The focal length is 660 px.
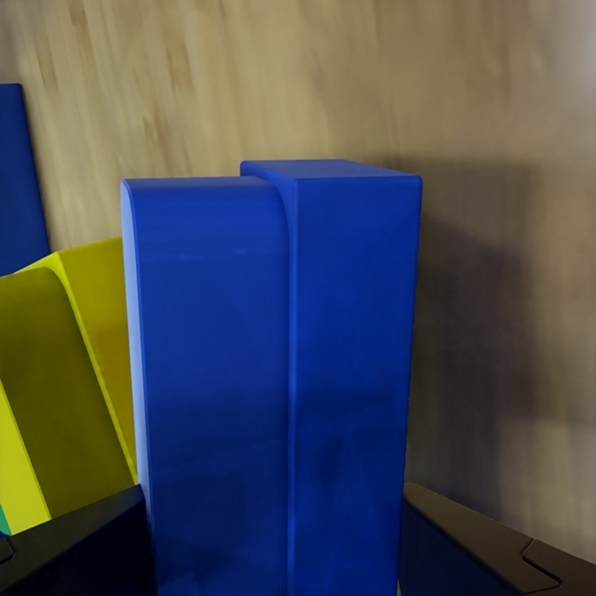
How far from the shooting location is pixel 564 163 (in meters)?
0.110

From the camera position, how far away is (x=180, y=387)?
0.090m

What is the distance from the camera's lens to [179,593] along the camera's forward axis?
0.099 m

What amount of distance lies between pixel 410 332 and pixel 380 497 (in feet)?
0.090

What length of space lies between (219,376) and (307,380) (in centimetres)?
1.3

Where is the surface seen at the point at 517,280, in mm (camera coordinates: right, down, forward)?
(40, -3, 121)

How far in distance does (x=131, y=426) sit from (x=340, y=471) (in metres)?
0.076

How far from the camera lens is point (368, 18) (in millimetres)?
126

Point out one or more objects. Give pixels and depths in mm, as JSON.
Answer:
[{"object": "long blue block", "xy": [271, 272], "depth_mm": 90}]

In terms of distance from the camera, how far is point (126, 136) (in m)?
0.188

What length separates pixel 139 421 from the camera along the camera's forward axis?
0.336 feet

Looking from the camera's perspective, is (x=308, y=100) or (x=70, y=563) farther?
(x=308, y=100)

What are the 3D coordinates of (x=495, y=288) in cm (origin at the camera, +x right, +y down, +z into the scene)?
(3.7, -0.2, 12.4)

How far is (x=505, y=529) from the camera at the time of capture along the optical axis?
8.7 centimetres

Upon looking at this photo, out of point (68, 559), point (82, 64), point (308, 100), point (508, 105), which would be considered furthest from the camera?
point (82, 64)

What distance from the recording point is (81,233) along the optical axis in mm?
219

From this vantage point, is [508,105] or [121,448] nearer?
[508,105]
